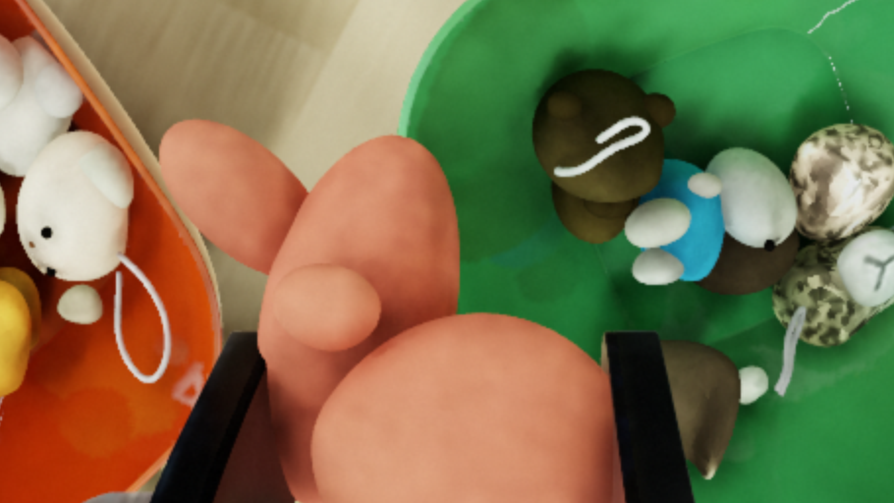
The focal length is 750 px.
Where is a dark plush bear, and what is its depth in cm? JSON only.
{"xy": [596, 152], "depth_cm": 19.8}
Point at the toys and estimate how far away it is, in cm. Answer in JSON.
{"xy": [59, 183], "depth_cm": 18.6}
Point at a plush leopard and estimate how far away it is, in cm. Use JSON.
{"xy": [828, 274], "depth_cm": 23.8}
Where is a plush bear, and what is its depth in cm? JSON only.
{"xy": [733, 183], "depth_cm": 22.5}
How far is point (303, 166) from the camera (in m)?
0.239
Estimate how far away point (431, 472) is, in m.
0.070
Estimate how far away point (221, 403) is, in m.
0.078
